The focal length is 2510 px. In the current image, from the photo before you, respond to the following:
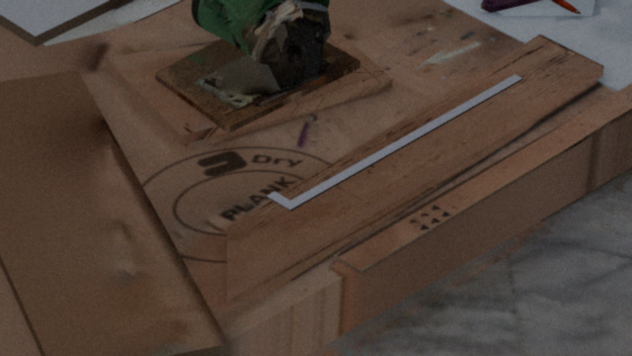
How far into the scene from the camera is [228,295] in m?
3.446

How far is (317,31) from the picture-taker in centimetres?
384.7

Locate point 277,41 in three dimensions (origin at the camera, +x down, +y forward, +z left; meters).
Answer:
(-0.206, 3.777, 0.057)

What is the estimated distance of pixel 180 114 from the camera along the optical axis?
3.798 m

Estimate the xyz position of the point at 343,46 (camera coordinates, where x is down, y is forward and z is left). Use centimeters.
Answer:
(-20.7, 397.9, -4.3)

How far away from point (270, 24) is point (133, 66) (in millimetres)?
254

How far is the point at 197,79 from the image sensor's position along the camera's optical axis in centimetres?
386.4

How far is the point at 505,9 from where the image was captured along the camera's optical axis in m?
4.122

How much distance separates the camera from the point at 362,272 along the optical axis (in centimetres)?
351.3

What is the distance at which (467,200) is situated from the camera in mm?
3663

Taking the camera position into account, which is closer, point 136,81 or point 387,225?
point 387,225

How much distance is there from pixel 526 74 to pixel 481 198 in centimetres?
33.6

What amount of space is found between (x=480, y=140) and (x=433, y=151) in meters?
0.081

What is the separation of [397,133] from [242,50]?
31.7cm

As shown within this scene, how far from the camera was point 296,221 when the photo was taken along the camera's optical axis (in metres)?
3.581

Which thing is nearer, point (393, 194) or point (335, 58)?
point (393, 194)

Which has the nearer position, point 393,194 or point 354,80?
point 393,194
